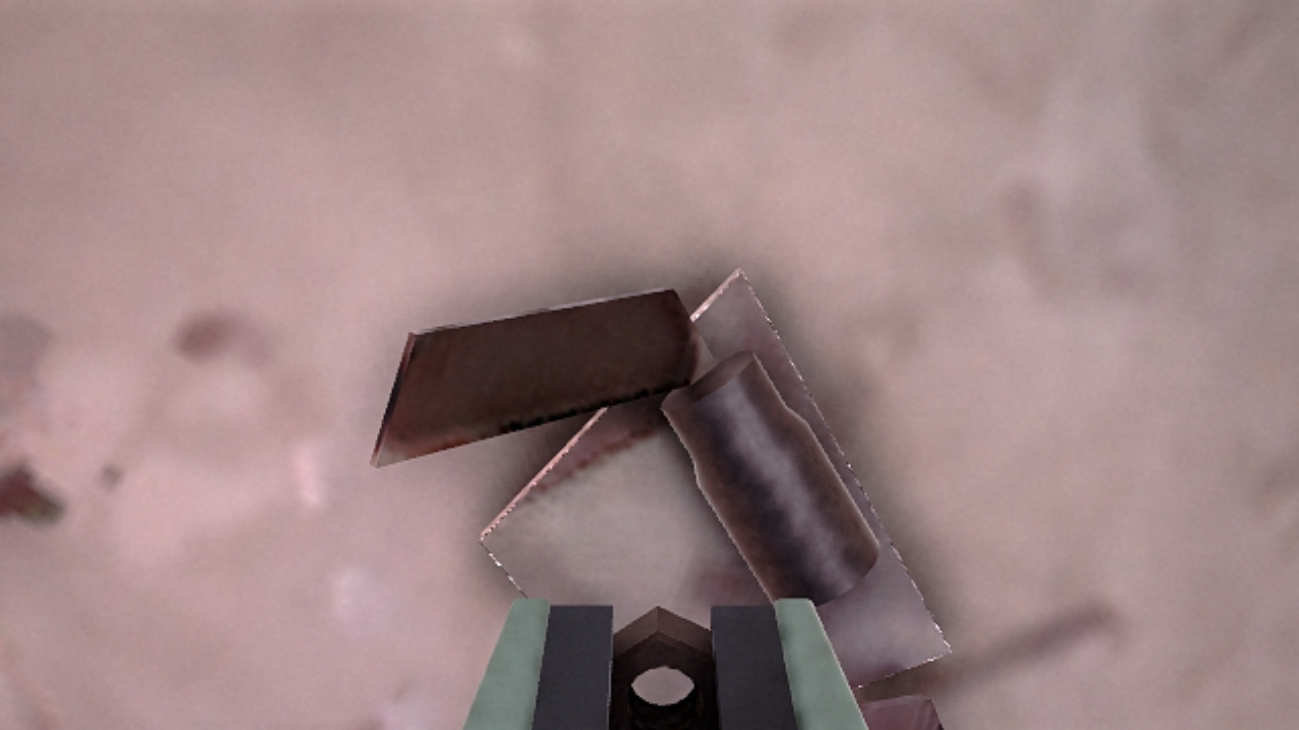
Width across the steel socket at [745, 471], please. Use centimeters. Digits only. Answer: 2.0
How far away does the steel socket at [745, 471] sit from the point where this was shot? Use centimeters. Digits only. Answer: 19.3
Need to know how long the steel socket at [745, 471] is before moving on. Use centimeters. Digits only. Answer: 4.0
